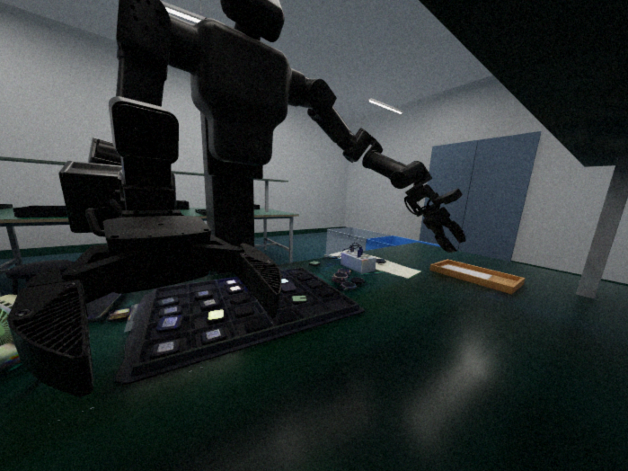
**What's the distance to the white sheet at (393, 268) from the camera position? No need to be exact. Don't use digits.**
Ninety-two centimetres

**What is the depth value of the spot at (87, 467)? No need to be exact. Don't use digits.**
Twenty-three centimetres

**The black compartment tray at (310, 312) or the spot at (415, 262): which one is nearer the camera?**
The black compartment tray at (310, 312)

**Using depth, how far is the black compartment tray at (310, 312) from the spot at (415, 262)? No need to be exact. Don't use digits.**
Sixty-nine centimetres

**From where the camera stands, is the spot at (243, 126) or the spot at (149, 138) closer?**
The spot at (149, 138)

